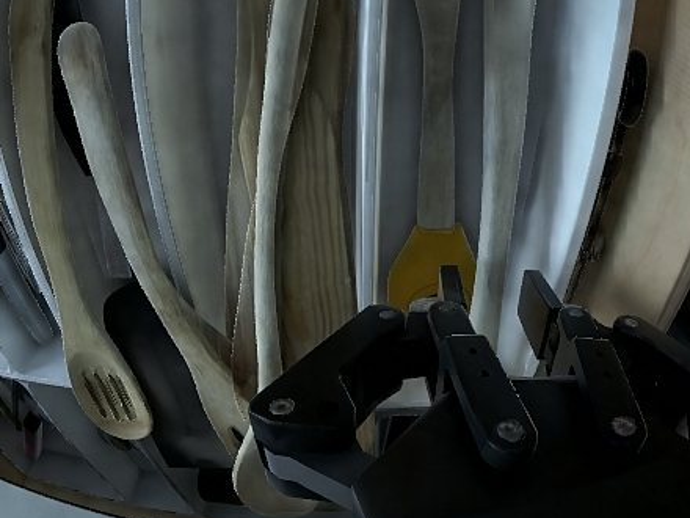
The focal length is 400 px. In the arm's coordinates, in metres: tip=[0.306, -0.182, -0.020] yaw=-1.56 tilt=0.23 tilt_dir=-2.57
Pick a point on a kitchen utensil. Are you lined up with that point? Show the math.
Kitchen utensil: at (502, 16)
Spot straight below the gripper: (462, 225)
Offset right in the image ≈ 0.005 m
Offset up in the image ≈ 0.110 m
Image right, in the arm's axes = (cos(yaw), sin(yaw)) = (cos(-1.56), sin(-1.56)) = (0.011, -1.000)
Image up, in the arm's axes = (-sin(yaw), cos(yaw)) = (1.000, 0.011)
Move = offset right * image right + offset up * image up = 0.005 * (0.011, -1.000) + 0.110 * (1.000, 0.011) = (0.110, -0.004) m
Target = tip + move = (0.306, -0.182) + (0.110, -0.004) = (0.416, -0.186) m
Distance to move = sqrt(0.110^2 + (-0.004)^2) = 0.110 m
Lined up (within 0.02 m)? 0.110 >= 0.02, so no
